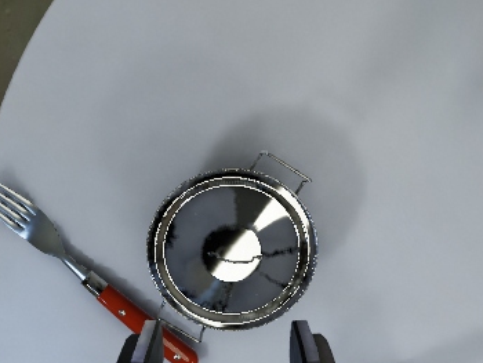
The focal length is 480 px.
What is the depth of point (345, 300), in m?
0.326
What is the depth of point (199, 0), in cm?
28.6
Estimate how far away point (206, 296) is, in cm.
28.5
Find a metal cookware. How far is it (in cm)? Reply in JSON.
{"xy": [207, 228], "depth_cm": 27.4}
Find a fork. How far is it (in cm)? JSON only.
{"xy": [108, 296], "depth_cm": 31.3}
